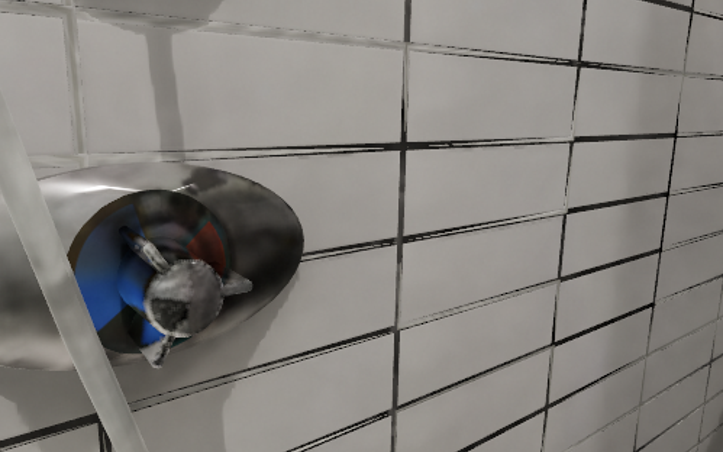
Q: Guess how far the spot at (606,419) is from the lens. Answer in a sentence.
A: The camera sees the spot at (606,419) at a depth of 699 millimeters.
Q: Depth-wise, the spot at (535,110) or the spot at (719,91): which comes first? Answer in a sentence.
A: Of the spot at (535,110) and the spot at (719,91), the lower depth value goes to the spot at (535,110).
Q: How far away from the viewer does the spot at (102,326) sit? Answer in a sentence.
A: Along the camera's viewing axis, the spot at (102,326) is 263 millimeters out.
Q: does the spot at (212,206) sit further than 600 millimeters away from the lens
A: no
